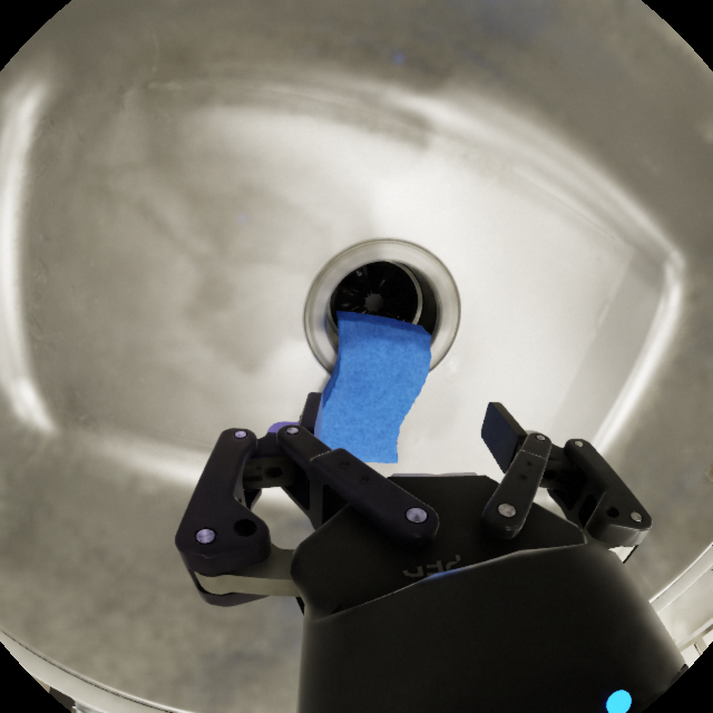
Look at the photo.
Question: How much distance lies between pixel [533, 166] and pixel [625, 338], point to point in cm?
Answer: 22.0cm

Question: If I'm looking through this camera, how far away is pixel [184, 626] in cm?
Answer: 14.0cm

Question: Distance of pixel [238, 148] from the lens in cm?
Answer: 16.0cm

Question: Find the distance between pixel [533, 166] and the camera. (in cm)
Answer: 17.7cm

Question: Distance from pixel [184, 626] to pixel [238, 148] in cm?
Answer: 32.8cm

